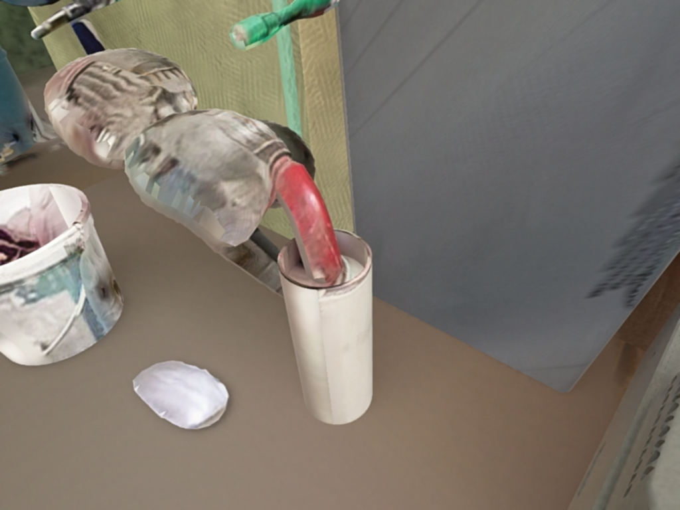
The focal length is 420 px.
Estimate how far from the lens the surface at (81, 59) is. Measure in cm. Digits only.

63.4

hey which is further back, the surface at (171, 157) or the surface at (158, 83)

surface at (158, 83)

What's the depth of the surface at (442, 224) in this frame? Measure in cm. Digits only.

63.5

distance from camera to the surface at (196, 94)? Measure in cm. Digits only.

57.8

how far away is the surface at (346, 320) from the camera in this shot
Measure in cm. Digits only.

50.8

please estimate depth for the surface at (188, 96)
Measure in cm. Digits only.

55.5

